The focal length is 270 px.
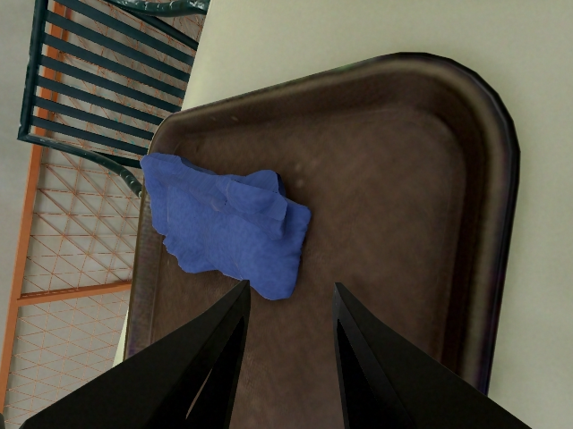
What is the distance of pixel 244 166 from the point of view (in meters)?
0.215

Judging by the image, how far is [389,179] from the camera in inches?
5.34

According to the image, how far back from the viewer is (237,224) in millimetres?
172

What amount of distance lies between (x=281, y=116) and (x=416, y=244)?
0.386 ft

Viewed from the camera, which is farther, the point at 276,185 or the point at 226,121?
the point at 226,121

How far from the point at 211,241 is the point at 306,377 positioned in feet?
0.356

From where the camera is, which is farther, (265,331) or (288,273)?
(265,331)

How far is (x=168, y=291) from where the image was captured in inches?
11.26

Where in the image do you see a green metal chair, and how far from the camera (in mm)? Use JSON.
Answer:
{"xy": [38, 7], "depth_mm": 779}

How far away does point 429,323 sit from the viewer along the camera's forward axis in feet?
0.391

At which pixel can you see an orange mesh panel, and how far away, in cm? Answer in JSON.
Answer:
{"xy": [63, 294], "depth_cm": 136.4}

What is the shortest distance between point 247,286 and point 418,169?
96 millimetres

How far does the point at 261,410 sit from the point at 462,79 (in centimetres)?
22.3

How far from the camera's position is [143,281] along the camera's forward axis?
30.1 centimetres

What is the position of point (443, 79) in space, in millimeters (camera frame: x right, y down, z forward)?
(62, -53, 104)

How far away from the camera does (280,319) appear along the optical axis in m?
0.179

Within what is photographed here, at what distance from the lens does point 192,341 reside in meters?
0.064

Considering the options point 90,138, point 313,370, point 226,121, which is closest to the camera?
point 313,370

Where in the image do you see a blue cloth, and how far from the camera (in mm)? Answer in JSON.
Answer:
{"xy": [209, 237], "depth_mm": 198}

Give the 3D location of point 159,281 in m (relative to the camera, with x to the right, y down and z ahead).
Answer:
(-0.139, 0.075, 0.301)
